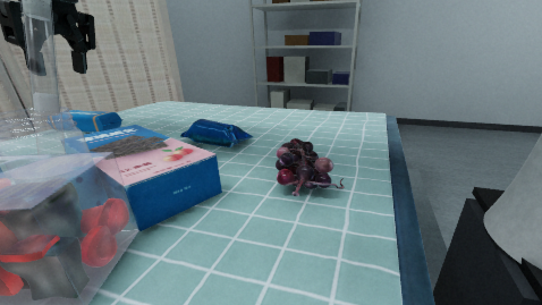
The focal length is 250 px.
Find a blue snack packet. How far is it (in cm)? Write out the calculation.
Pixel: (206, 133)
Opposite edges: (189, 128), (248, 138)
Apparent span = √((248 - 189)² + (138 - 128)²) = 60 px
Real span ≈ 10.7 cm
Depth = focal length · real span / apparent span = 250 · 10.7 / 60 = 44.6 cm
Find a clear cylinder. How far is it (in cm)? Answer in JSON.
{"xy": [39, 70], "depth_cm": 21.6}
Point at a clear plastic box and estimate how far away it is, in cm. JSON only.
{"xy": [84, 213], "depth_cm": 17.4}
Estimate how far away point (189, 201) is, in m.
0.275
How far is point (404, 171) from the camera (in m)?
0.366
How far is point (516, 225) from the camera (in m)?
0.212
